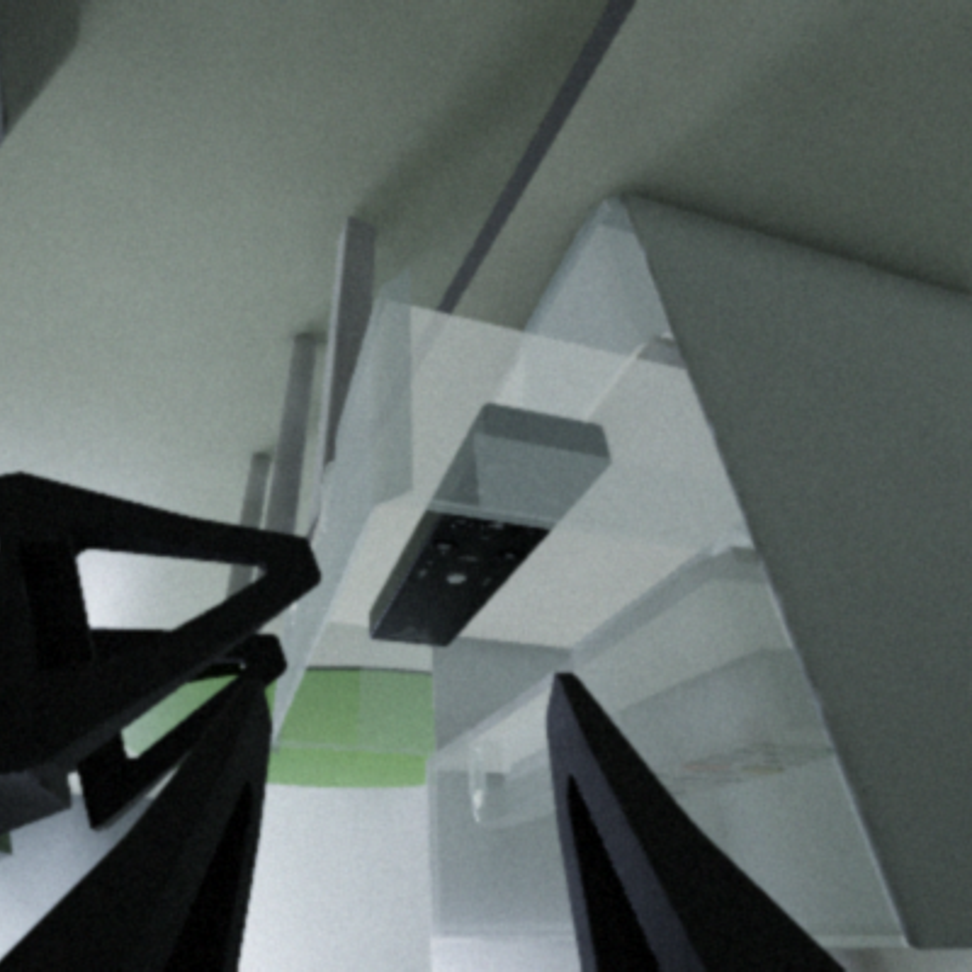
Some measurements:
> Operator check: point 951,523 left or right of TCP? Tell me briefly.
Right!
> Is the tool tip left of point 686,358? Return a boolean.
true
> Work out how far point 686,358 is from the camera's viewpoint. Tell me briefly.
15.9 cm.
> How far back from the lens is point 951,523? Tell me briefly.
It's roughly 14.9 cm from the lens.
